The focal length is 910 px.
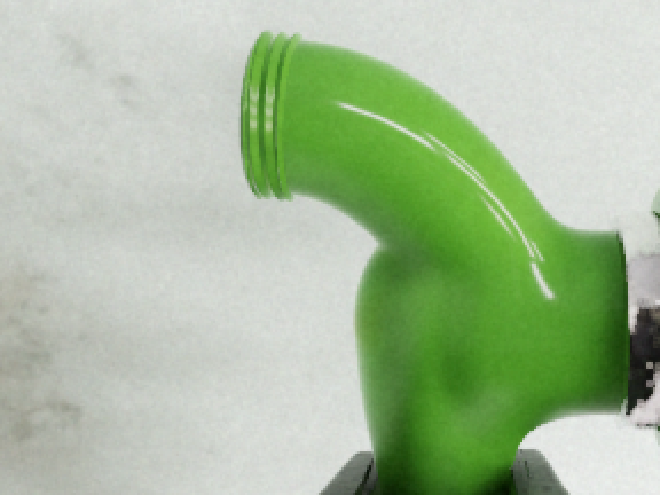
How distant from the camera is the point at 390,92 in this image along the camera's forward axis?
10.6 cm

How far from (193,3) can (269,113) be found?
7.2cm

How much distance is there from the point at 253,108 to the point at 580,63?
0.307 ft

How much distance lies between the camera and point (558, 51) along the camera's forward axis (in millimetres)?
175

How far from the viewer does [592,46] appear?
17.5 centimetres

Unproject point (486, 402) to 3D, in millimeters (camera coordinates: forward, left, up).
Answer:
(112, -20, -19)

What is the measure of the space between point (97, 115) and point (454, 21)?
0.067 metres

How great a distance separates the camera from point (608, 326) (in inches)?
4.13

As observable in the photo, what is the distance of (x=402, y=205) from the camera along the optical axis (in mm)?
107

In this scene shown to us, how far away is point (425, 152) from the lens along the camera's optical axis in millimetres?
105

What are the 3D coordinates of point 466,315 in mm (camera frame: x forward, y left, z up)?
(109, -16, -8)

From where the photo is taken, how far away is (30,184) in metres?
0.178

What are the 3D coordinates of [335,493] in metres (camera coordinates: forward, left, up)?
(0.119, -0.001, -0.032)

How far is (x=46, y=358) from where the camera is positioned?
0.189 meters

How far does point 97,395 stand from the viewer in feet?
0.632
